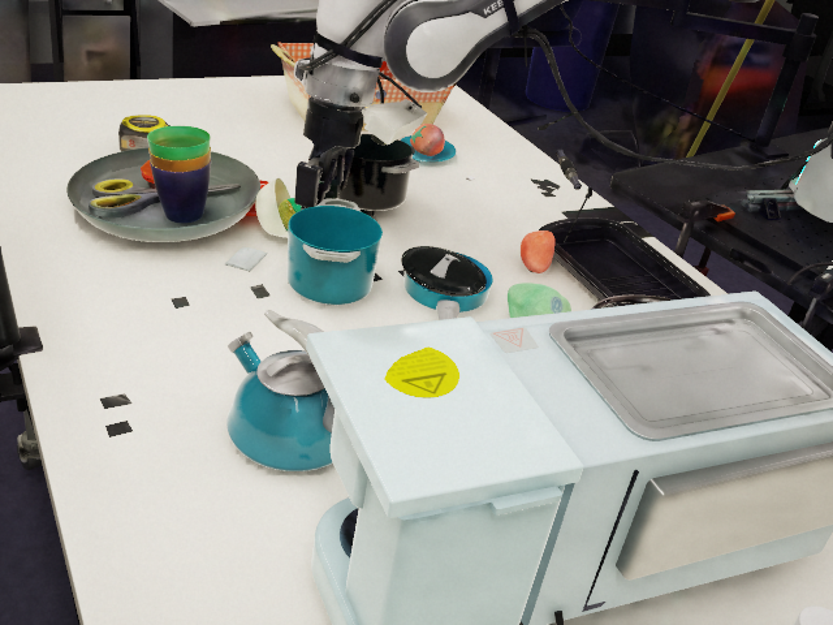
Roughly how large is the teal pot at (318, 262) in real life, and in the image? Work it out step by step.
Physical size ≈ 10.9 cm
Opposite edges: (287, 250), (378, 253)
Apparent size = sqrt((378 - 287)^2 + (253 - 250)^2) = 91 px
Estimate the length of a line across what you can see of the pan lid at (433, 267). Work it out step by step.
Physical size ≈ 11.1 cm
Opposite edges: (402, 257), (485, 285)
Apparent size = sqrt((485 - 402)^2 + (285 - 257)^2) = 88 px
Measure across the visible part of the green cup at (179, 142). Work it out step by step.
Physical size ≈ 7.4 cm
Opposite edges: (148, 142), (209, 142)
Apparent size = 209 - 148 = 61 px
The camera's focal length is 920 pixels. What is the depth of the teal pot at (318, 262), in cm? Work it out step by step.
Distance from the camera = focal length * physical size / apparent size = 920 * 10.9 / 91 = 110.2 cm
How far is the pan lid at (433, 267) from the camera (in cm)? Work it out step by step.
Distance from the camera = focal length * physical size / apparent size = 920 * 11.1 / 88 = 116.0 cm
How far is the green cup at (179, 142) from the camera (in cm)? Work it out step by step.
Distance from the camera = focal length * physical size / apparent size = 920 * 7.4 / 61 = 111.6 cm
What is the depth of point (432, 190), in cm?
142.5
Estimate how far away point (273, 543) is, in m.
0.79
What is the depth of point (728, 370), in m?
0.76
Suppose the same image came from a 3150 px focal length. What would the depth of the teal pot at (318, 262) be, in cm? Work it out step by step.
Distance from the camera = focal length * physical size / apparent size = 3150 * 10.9 / 91 = 377.3 cm
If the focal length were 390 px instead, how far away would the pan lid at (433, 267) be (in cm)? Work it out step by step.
Distance from the camera = focal length * physical size / apparent size = 390 * 11.1 / 88 = 49.2 cm
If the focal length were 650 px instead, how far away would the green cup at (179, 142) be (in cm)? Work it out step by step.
Distance from the camera = focal length * physical size / apparent size = 650 * 7.4 / 61 = 78.9 cm
